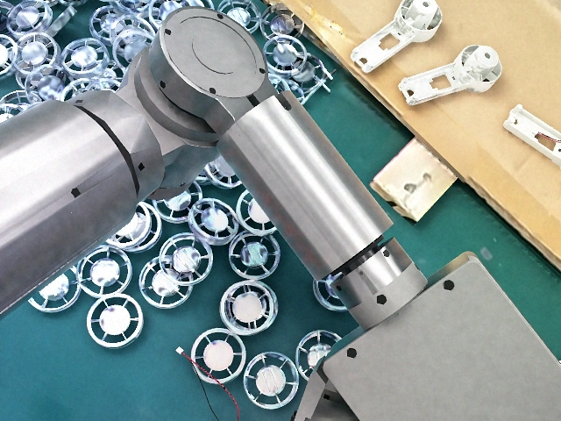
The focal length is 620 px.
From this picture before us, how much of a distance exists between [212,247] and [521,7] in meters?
0.367

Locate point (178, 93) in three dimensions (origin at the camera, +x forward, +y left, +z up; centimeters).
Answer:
(31.4, 5.2, 5.9)

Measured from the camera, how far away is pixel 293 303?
0.471 meters

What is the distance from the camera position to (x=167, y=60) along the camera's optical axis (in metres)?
0.307

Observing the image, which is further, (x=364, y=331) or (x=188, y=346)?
(x=188, y=346)

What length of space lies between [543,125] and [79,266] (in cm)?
39.4

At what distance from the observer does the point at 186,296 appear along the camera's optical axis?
45.4 cm

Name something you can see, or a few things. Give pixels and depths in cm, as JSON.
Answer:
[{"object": "small block", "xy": [415, 178], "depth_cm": 51.0}, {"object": "silver wheel", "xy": [321, 350], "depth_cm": 45.8}, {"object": "white housing", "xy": [524, 127], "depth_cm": 52.4}]

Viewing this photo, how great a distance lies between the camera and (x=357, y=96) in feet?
1.804

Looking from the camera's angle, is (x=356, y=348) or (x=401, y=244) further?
(x=401, y=244)

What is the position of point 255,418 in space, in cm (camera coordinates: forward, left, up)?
(43.6, 1.8, -14.7)

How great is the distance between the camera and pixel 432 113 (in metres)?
0.518

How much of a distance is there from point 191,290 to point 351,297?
18.5 cm

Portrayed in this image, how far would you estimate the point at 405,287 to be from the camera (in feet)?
0.989

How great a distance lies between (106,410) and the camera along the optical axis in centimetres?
42.7

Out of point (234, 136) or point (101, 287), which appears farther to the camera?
point (101, 287)

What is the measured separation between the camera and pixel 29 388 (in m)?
0.427

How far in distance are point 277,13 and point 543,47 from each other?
0.807 feet
